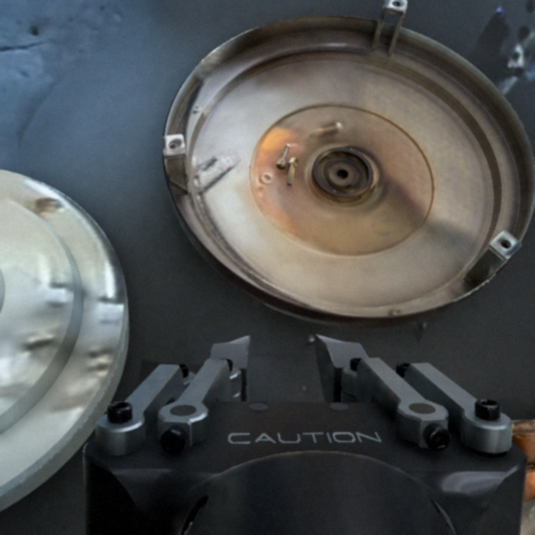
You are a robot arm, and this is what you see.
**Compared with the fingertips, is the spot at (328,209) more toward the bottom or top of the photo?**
top

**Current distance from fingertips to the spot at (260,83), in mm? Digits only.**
197

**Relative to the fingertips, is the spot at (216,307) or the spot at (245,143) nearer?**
spot at (216,307)

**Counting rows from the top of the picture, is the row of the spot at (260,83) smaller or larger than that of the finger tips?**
smaller

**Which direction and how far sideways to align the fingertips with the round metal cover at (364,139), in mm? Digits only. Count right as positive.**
57

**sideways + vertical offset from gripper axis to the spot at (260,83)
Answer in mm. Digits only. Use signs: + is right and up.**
-9, 127

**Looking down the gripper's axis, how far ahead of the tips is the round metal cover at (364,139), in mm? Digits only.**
135

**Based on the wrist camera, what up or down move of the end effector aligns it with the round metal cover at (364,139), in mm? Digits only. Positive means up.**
91

